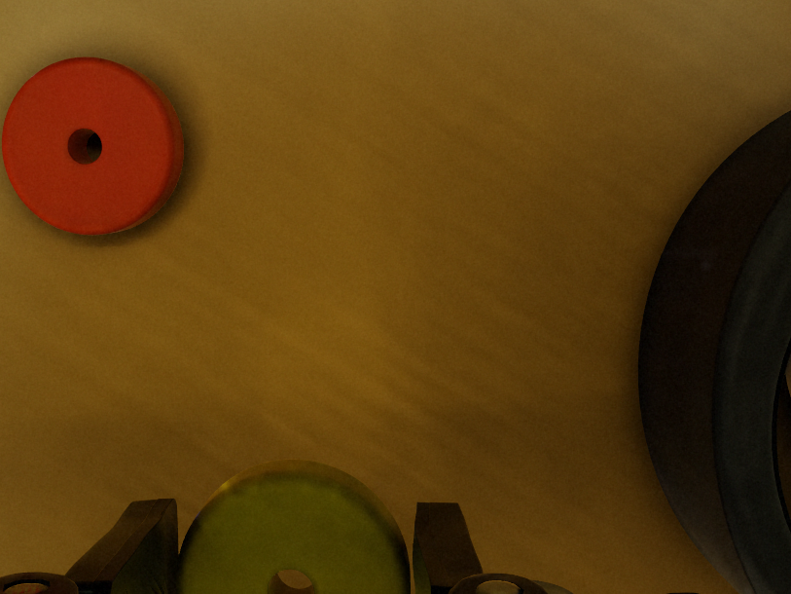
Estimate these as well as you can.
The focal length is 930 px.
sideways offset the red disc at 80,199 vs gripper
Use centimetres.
Maybe 4.9 cm to the left.

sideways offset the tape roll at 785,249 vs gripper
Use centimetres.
Maybe 8.1 cm to the right.

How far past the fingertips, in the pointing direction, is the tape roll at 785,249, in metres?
The tape roll at 785,249: 0.005 m.

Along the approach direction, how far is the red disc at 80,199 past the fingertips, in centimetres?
Roughly 4.6 cm ahead of the tips.

